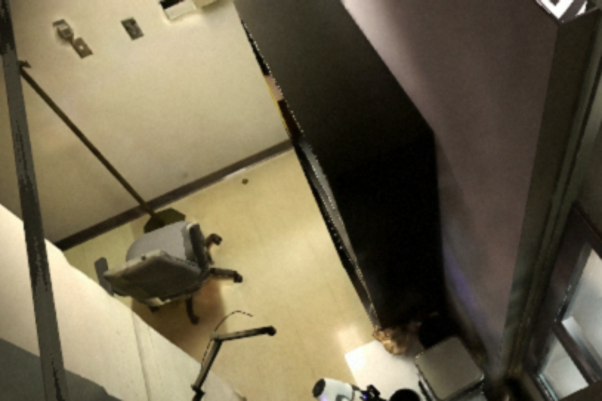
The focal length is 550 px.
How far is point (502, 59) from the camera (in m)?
0.945
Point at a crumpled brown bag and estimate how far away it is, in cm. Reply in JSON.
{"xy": [386, 336], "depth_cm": 240.8}
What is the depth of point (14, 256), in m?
1.605
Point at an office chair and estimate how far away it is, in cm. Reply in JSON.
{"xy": [173, 258], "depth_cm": 274.0}
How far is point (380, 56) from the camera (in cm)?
169.3
